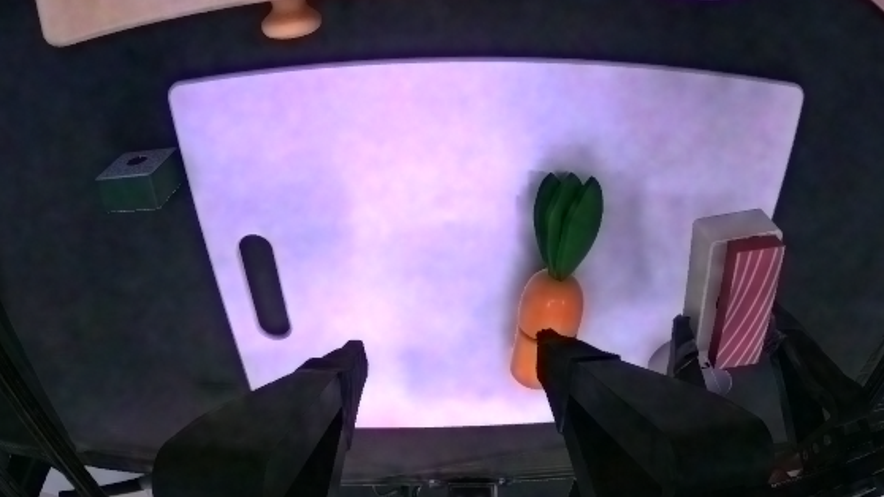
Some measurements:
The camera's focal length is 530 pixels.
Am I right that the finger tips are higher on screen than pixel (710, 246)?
No.

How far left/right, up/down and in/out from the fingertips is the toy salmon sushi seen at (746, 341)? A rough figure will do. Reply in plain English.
Go 6 inches right, 1 inch down and 2 inches forward.

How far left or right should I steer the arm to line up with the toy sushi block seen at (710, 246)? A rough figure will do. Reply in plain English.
I'd say 4 inches right.

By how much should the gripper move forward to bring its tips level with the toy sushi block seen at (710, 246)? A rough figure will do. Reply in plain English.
The toy sushi block seen at (710, 246) is 2 inches ahead.

